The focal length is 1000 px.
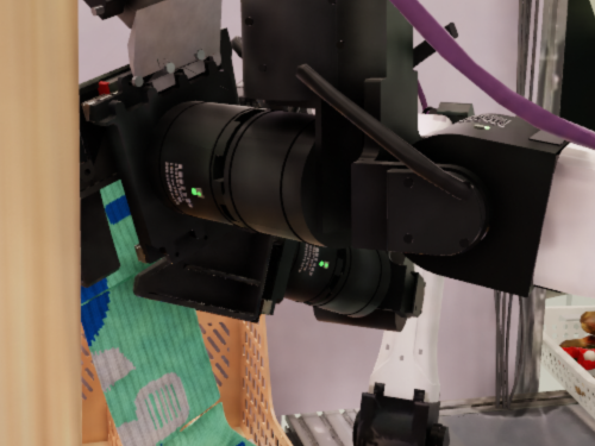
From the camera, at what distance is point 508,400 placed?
51.89 inches

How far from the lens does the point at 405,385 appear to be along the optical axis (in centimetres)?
95.3

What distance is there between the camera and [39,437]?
230 millimetres

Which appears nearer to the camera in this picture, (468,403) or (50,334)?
(50,334)

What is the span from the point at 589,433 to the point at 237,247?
78.5 cm

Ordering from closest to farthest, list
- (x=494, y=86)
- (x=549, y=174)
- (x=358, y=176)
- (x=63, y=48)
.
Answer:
(x=63, y=48) → (x=494, y=86) → (x=549, y=174) → (x=358, y=176)

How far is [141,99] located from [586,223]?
0.727 feet

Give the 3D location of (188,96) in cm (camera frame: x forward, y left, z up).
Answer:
(49.4, 5.4, 6.3)

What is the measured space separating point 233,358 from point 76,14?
1020mm

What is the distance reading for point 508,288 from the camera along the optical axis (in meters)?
0.384

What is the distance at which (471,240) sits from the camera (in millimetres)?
372

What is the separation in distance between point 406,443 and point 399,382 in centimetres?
5.7

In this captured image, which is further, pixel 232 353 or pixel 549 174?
pixel 232 353

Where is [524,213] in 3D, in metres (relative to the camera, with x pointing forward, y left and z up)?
(0.375, -0.085, 0.004)

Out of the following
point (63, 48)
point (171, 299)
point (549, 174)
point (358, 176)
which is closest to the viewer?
point (63, 48)

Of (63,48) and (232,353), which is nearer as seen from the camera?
(63,48)

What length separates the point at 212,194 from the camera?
452 mm

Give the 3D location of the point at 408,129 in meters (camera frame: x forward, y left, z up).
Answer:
(0.435, -0.049, 0.041)

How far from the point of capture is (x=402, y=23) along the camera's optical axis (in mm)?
417

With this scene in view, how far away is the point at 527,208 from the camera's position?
0.374 metres

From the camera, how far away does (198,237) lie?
512 mm

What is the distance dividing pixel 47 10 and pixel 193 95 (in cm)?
28.5
